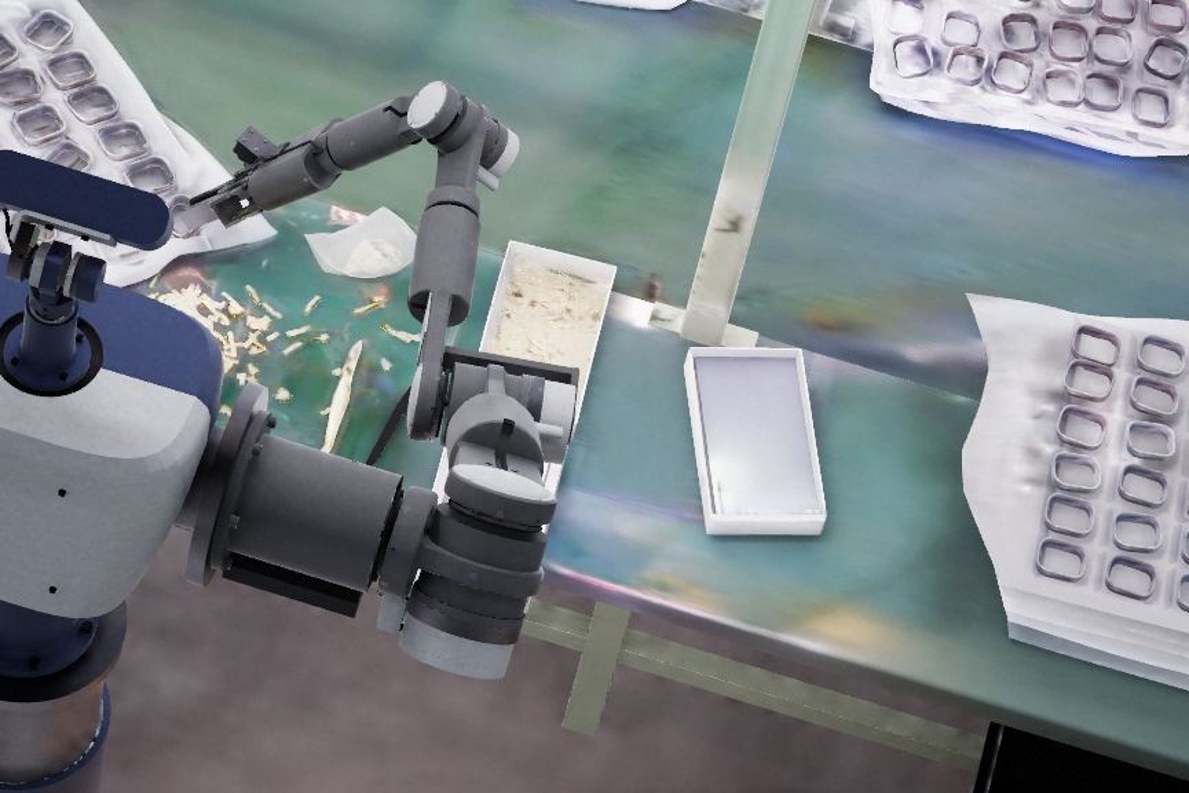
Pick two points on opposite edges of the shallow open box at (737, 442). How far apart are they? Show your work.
Physical span ≈ 12.1 cm
Edges: (695, 448), (814, 432)
Span in the image = sqrt((814 - 695)^2 + (448 - 432)^2) = 120 px
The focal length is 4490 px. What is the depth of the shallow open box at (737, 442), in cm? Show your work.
Depth = focal length * physical span / span in the image = 4490 * 12.1 / 120 = 452.7 cm
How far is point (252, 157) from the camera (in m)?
4.395
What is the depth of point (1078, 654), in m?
4.375
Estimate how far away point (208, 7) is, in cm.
472.1
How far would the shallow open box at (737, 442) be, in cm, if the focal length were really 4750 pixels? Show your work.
Depth = focal length * physical span / span in the image = 4750 * 12.1 / 120 = 479.0 cm
